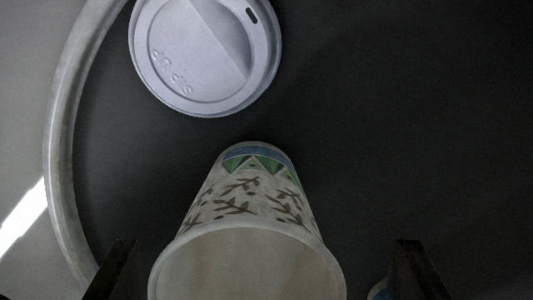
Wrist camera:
(1) Given the gripper's current pointing direction, how far ahead of the fingertips is pixel 296,94? In centimeters, please. Round it. Number only.
Solution: 13
(2) Given the gripper's current pointing direction, how far ahead of the fingertips is pixel 92,252? In centimeters, please. Round it. Number only.
Solution: 12
(3) Given the gripper's current pointing direction, how far ahead of the fingertips is pixel 161,67? In centimeters, please. Round it. Number only.
Solution: 11
(4) What's the left-right separation from the fingertips to pixel 296,94? In centimeters, please. Round it. Number only. Positive means right.
Solution: 2
(5) What move in the plane normal to the approach direction makes the tool tip face pixel 92,252 head-on? In centimeters, please. Round it. Number only. Positive means right and down.
Solution: [-14, 11]
(6) sideways and vertical correction to aim the gripper at pixel 161,67? In centimeters, please. Round it. Number only. Use signs: + is right and down.
Solution: [-6, -4]
